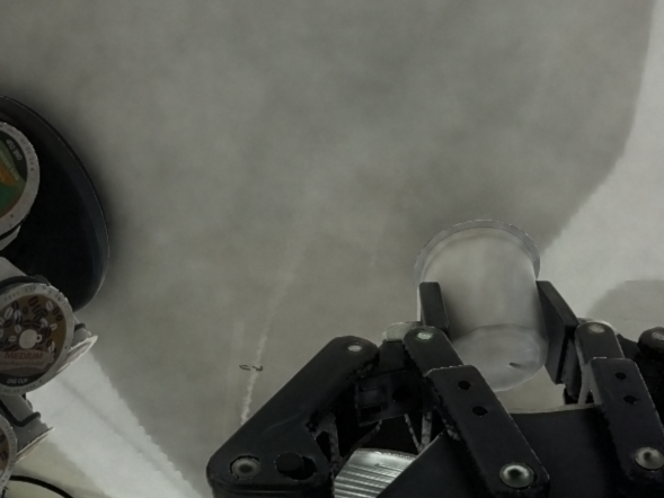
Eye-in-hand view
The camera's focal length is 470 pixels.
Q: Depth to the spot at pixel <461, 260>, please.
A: 156 millimetres
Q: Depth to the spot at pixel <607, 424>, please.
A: 76 millimetres
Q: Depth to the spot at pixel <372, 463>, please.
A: 283 millimetres
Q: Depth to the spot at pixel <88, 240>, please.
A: 220 millimetres
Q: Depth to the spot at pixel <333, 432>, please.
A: 103 millimetres
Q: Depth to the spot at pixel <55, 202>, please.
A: 207 millimetres
